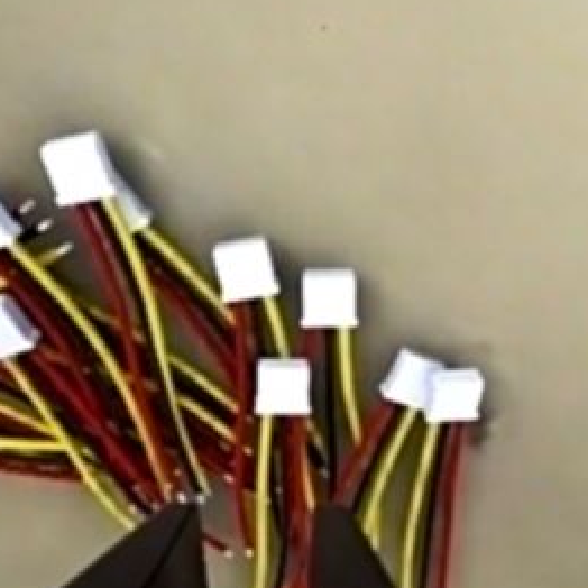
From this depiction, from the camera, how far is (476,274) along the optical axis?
112 mm

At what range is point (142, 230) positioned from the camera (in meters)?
0.108

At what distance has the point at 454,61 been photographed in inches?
3.99

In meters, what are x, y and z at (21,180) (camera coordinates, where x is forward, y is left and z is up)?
(0.110, 0.032, 0.013)

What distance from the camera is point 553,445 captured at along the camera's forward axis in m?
0.122

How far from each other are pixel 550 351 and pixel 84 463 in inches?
2.52

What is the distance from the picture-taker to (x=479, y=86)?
0.336 feet

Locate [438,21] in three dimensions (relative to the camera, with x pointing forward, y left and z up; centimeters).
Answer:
(10.0, -1.6, 2.9)

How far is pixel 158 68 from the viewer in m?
0.103

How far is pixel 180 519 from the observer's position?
0.071 metres

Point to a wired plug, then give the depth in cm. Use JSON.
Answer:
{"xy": [279, 373], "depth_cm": 10.9}

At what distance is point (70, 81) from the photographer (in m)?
0.104
